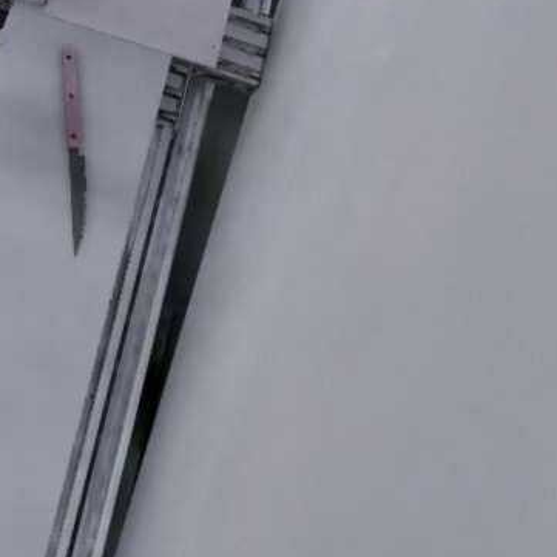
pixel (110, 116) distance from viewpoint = 1.41 meters
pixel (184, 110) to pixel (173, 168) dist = 0.07 meters
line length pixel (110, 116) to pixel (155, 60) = 0.09 meters
